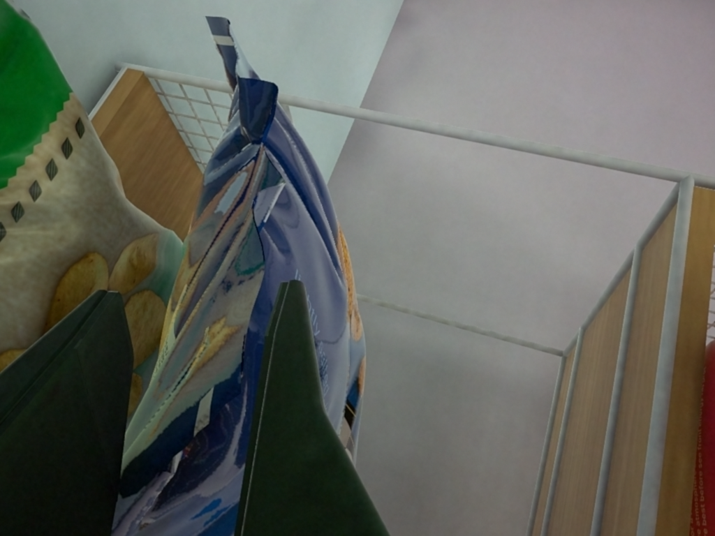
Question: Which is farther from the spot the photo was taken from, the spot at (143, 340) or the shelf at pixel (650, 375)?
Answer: spot at (143, 340)

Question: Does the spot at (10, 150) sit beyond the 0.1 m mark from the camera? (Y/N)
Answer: Y

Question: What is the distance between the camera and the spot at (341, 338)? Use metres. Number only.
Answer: 0.150

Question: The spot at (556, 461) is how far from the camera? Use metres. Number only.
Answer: 0.296

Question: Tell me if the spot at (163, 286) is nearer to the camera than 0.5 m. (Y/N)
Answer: Y

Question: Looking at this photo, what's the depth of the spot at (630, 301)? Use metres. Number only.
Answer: 0.230

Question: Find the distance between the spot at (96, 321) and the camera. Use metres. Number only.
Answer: 0.069

